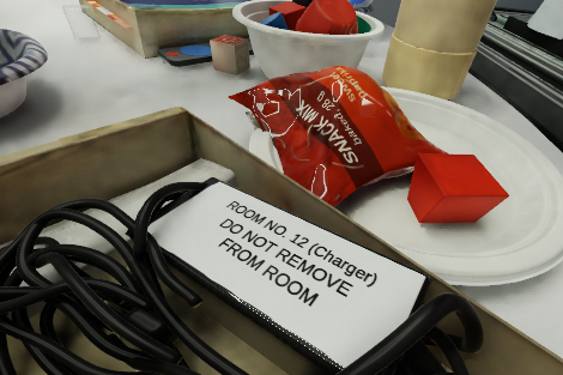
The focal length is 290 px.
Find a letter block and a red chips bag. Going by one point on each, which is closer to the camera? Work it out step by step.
Letter block: pixel (230, 49), depth ≈ 30.5 cm
Red chips bag: pixel (315, 147), depth ≈ 18.0 cm
Depths: 18.0 < 30.5
Answer: red chips bag
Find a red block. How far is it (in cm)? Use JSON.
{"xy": [450, 194], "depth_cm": 15.3}
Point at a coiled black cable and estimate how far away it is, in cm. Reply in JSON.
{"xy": [158, 319], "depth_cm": 9.2}
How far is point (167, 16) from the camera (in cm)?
32.4
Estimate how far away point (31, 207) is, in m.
0.132
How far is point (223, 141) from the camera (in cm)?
15.6
